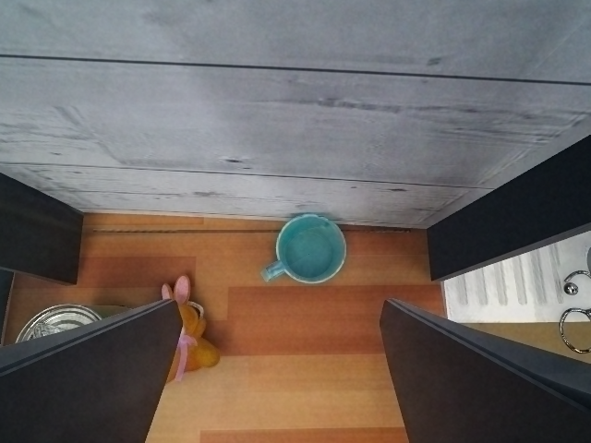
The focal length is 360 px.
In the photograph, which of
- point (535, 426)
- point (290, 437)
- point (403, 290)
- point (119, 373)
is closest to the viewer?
point (535, 426)

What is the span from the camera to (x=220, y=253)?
0.341 meters

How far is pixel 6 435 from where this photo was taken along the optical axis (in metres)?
0.045

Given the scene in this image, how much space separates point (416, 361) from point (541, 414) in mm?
39

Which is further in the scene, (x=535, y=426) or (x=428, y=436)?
(x=428, y=436)

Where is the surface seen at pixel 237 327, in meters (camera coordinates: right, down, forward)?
(-0.052, 0.095, 0.325)

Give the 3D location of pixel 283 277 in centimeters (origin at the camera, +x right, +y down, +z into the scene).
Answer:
(-1.2, 5.2, 33.7)

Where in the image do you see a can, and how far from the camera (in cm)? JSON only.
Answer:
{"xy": [116, 309], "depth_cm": 29.6}

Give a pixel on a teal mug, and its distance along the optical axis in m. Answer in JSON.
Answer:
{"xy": [322, 242], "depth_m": 0.342}

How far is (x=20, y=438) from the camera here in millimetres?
48

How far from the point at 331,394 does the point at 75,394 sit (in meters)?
0.291

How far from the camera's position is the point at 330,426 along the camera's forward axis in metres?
0.308

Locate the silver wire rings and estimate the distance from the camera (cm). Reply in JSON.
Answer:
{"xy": [563, 337], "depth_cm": 32.5}

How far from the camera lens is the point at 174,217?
0.348m

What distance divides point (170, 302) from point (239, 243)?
0.246 metres

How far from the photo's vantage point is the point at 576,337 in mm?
425

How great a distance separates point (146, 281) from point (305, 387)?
17.1 centimetres

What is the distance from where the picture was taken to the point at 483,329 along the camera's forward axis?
0.428 meters

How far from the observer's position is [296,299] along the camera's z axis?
33.2 centimetres

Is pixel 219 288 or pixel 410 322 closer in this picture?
pixel 410 322
